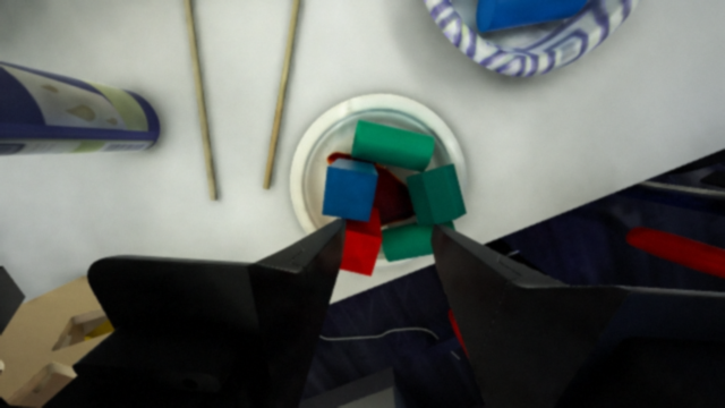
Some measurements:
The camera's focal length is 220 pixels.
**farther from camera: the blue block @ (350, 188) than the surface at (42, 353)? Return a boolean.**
False

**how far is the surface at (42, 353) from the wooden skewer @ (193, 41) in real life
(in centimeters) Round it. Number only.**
26

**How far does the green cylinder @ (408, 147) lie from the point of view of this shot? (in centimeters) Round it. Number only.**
16

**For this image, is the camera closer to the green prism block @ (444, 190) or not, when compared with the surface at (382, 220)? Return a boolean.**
True

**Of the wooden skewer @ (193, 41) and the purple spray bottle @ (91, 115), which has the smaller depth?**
purple spray bottle

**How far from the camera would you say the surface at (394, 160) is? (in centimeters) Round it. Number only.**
17

